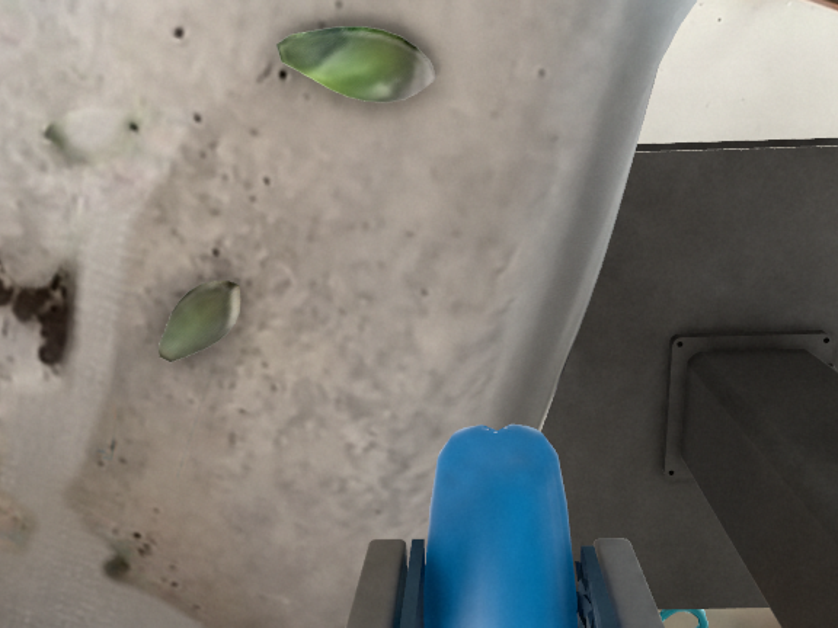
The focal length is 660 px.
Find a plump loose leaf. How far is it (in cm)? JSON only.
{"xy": [368, 73], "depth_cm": 15.3}
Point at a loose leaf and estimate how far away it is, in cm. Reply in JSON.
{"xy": [192, 311], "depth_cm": 17.3}
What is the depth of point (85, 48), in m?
0.157
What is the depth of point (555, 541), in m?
0.099
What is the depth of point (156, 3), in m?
0.154
